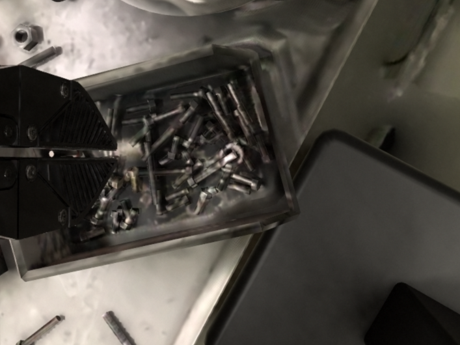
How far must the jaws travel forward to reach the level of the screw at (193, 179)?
7 centimetres
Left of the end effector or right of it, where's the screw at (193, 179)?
right
